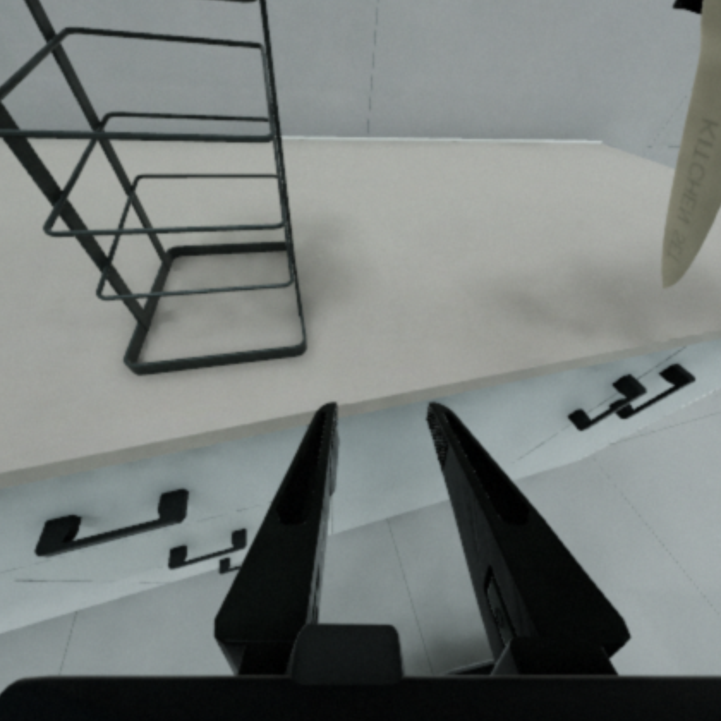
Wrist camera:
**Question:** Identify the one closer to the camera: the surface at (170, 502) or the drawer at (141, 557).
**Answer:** the surface at (170, 502)

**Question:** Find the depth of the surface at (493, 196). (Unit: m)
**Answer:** ~0.408 meters

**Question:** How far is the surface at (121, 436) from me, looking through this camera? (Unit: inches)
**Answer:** ~5.6 inches

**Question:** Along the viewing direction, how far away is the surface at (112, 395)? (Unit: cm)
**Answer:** ~15.7 centimeters

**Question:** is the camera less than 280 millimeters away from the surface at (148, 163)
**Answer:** no

